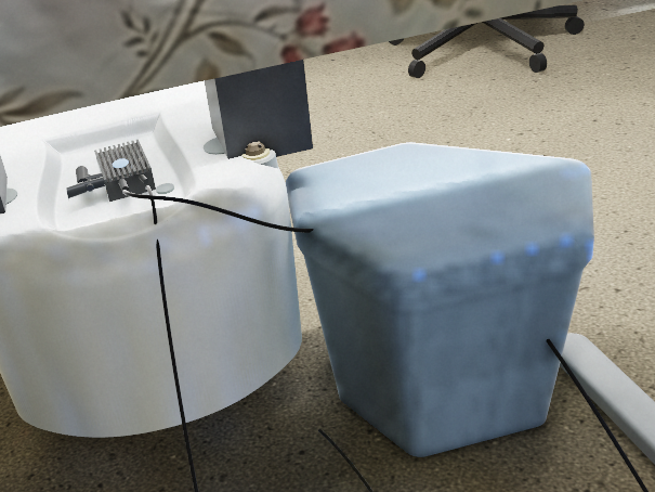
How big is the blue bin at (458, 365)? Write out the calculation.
Actual span ≈ 49.2 cm
Edges: (428, 144), (499, 436)
Span in the image = √((499 - 428)² + (436 - 144)²) = 301 px
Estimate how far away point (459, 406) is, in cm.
130.9
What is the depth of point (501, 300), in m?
1.20
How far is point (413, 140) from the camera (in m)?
2.38
